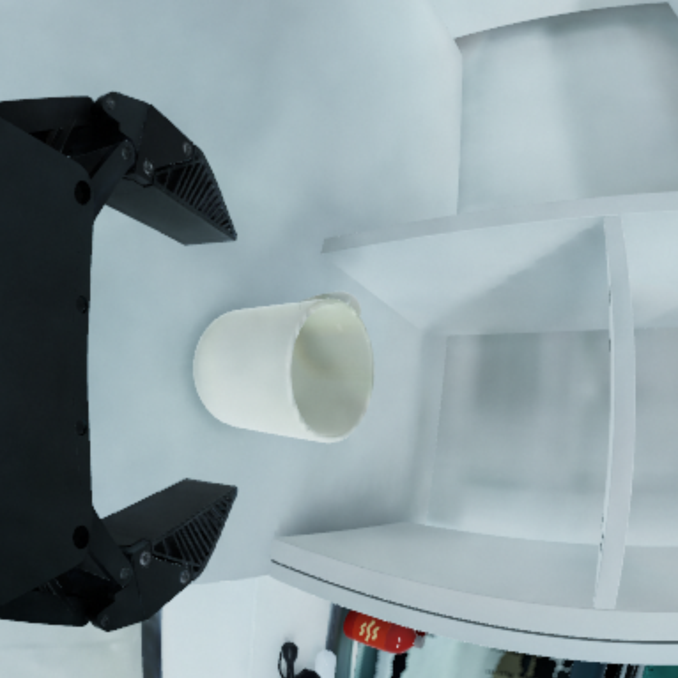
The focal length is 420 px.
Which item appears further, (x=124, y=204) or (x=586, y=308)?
(x=586, y=308)

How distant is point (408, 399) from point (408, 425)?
0.111 feet

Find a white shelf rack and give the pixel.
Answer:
(565,273)

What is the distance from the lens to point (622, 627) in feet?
0.507

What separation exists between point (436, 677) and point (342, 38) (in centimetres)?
128.5

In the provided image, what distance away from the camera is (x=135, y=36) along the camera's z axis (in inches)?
8.35

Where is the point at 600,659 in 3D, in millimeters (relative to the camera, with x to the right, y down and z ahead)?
(144, 189, 155)

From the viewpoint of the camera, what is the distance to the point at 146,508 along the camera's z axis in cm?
13.2

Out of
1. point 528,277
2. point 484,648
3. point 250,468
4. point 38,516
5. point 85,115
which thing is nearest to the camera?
point 38,516

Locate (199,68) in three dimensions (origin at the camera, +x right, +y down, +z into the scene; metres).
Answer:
(-0.113, -0.204, 0.260)

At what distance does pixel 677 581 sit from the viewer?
189mm

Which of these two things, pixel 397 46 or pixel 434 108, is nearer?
pixel 397 46

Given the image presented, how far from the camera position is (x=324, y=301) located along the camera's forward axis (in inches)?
9.07

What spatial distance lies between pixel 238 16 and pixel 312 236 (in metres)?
0.219

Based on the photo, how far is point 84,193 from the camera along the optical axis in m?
0.073

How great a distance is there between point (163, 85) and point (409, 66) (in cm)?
47.2

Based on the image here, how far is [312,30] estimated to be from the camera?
0.365 m

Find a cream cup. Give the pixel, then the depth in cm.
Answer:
(328,381), 28.7 cm

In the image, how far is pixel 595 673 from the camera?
1.787 feet
